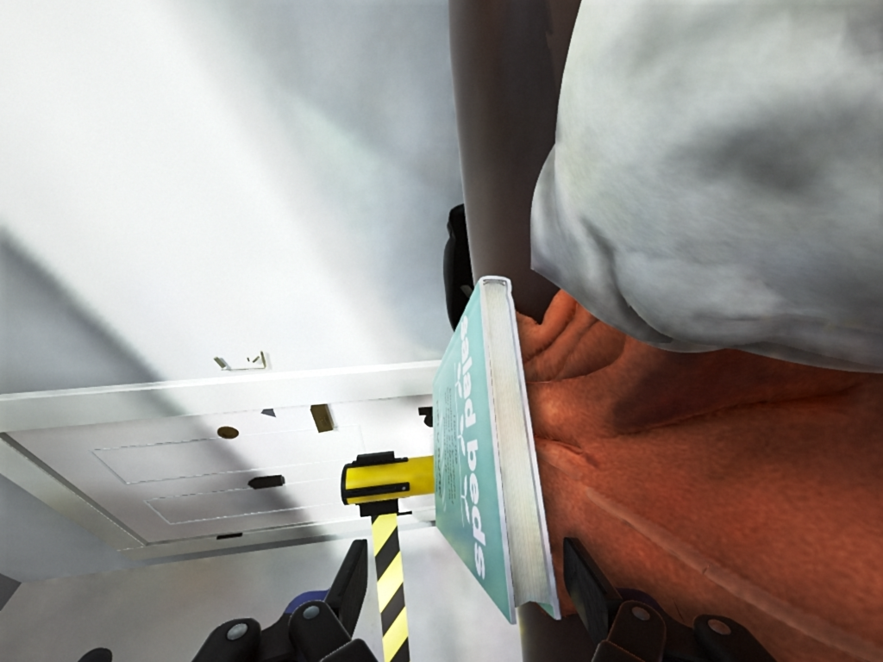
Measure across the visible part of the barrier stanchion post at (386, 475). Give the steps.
Actual span ≈ 11.1 cm
Edge pixels: (384, 451), (391, 513)
Span in the image = √((391 − 384)² + (513 − 451)²) = 62 px
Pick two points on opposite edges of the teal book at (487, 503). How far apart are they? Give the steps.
Actual span ≈ 16.4 cm
Edge pixels: (460, 318), (505, 617)
Span in the image = √((505 − 460)² + (617 − 318)²) = 302 px
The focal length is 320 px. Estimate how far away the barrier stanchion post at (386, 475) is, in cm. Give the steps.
Depth = focal length × actual span ÷ span in the image = 320 × 11.1 ÷ 62 = 57.3 cm
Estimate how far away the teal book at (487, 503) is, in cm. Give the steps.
Depth = focal length × actual span ÷ span in the image = 320 × 16.4 ÷ 302 = 17.4 cm
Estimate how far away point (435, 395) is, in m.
0.364
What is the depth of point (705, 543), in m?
0.114
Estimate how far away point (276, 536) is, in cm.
147.3
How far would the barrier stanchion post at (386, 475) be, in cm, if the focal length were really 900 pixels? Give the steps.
Depth = focal length × actual span ÷ span in the image = 900 × 11.1 ÷ 62 = 161.1 cm
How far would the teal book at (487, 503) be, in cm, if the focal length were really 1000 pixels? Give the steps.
Depth = focal length × actual span ÷ span in the image = 1000 × 16.4 ÷ 302 = 54.3 cm
